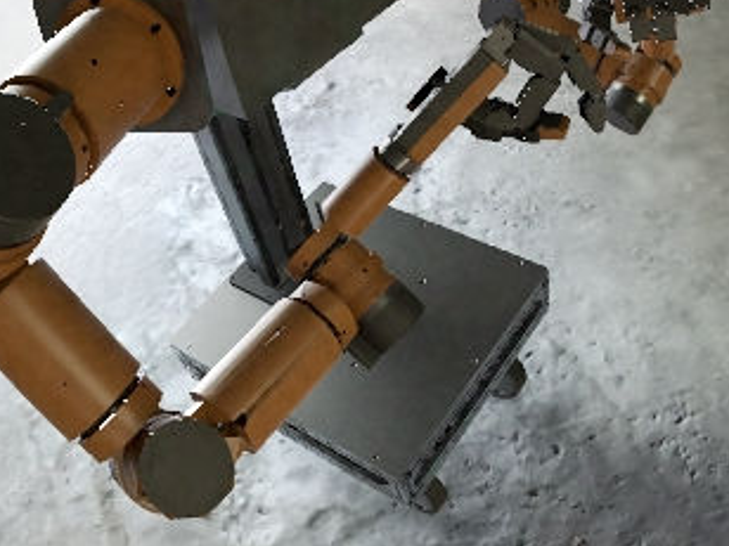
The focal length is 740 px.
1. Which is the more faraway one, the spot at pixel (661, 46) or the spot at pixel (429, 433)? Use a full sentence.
For the spot at pixel (661, 46) versus the spot at pixel (429, 433), the deeper object is the spot at pixel (429, 433).
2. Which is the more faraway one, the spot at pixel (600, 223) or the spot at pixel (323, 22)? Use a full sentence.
For the spot at pixel (600, 223) versus the spot at pixel (323, 22), the deeper object is the spot at pixel (600, 223).
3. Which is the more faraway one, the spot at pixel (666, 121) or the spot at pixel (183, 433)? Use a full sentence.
For the spot at pixel (666, 121) versus the spot at pixel (183, 433), the deeper object is the spot at pixel (666, 121).
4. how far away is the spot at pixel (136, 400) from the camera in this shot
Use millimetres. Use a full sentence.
From where the picture was taken, the spot at pixel (136, 400) is about 674 millimetres away.
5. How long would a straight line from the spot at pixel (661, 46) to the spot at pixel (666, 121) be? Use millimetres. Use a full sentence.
The vector from the spot at pixel (661, 46) to the spot at pixel (666, 121) has a length of 1463 millimetres.
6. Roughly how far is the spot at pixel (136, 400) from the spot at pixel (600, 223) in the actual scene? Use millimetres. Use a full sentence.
A string stretched from the spot at pixel (136, 400) to the spot at pixel (600, 223) would measure 1668 millimetres.
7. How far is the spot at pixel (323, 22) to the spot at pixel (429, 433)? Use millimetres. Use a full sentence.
Measured in 3D, the distance from the spot at pixel (323, 22) to the spot at pixel (429, 433) is 705 millimetres.
